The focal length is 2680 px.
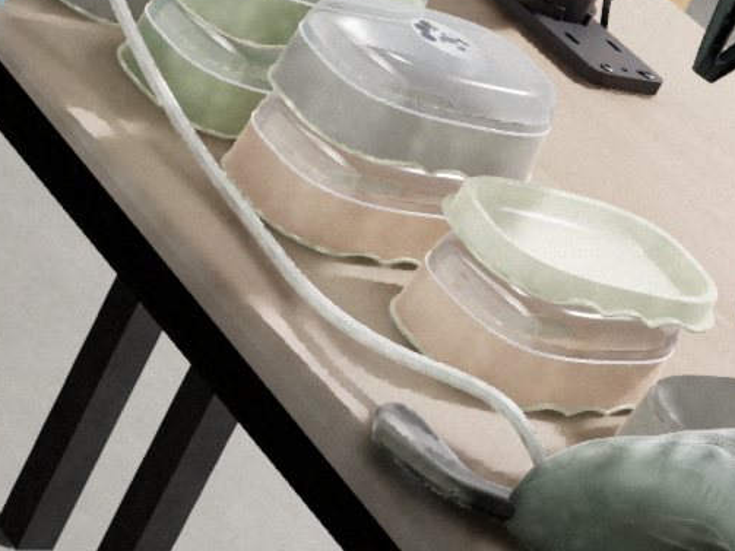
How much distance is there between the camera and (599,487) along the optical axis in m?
1.084

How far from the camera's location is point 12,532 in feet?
7.806

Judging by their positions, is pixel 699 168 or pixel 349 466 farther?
pixel 699 168

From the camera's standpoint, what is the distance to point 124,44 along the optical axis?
1371mm

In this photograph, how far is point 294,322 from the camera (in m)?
1.195

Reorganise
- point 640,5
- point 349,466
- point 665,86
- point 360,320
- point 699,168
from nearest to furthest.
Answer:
point 349,466 → point 360,320 → point 699,168 → point 665,86 → point 640,5

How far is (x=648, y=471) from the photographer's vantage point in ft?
3.533

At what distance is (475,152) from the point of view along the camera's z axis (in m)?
1.286

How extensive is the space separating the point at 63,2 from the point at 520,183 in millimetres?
279

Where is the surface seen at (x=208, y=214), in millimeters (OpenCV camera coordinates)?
(-75, -29, 1253)

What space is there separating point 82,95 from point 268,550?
131.5cm

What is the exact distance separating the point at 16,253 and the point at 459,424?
1741mm

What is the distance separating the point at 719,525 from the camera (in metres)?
1.056

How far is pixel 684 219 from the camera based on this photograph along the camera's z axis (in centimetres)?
155.5

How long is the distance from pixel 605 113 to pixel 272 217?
43.8 cm

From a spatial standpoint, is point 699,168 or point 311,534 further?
point 311,534

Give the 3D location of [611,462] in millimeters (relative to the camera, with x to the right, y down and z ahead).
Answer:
(99, 76, 1091)
